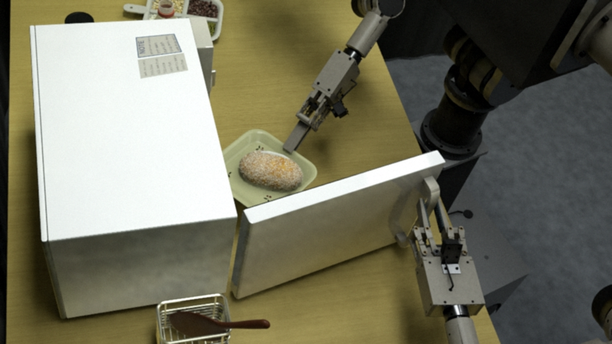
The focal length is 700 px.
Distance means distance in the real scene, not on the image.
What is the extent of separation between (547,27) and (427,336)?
0.546 metres

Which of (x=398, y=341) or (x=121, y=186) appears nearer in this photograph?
(x=121, y=186)

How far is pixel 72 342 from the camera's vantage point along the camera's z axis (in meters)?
1.093

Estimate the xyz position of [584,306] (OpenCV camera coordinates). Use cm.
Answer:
(87.1, 41.9, 218.9)

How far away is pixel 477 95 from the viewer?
139.8 centimetres

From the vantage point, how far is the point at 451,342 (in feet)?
3.266

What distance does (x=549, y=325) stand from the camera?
212.5cm

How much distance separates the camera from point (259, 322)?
3.247 ft

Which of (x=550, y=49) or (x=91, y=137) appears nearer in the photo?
(x=91, y=137)

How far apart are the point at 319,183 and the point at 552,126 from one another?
1.590 metres

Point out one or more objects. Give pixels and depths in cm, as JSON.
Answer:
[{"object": "white divided plate", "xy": [127, 6], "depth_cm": 153.6}, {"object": "brown spoon", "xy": [189, 319], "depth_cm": 106.9}, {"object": "white microwave oven", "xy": [131, 202], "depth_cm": 97.1}, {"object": "wire utensil holder", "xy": [222, 310], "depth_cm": 110.8}, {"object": "coconut bun", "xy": [281, 176], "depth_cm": 119.0}]

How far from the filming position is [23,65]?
1.418 meters

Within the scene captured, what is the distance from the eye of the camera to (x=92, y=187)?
975 mm

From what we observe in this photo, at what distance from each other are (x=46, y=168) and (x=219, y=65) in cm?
59.9

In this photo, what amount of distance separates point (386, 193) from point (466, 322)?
0.759 feet

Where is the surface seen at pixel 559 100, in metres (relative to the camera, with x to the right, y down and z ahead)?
(0.994, -0.283, 2.750)

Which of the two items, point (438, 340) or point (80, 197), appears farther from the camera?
point (438, 340)

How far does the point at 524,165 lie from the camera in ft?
8.233
